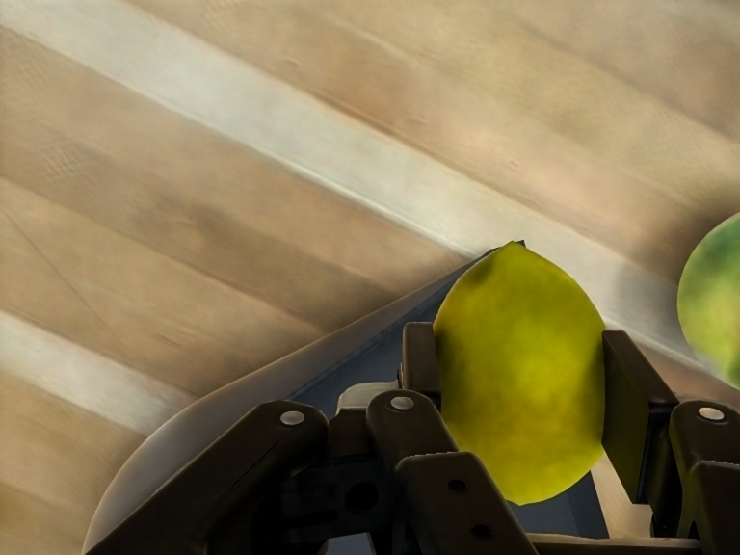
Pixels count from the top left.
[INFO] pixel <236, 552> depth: 10 cm
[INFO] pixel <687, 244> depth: 26 cm
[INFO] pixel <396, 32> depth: 24 cm
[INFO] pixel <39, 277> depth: 28 cm
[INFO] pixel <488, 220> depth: 26 cm
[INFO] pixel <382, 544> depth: 12 cm
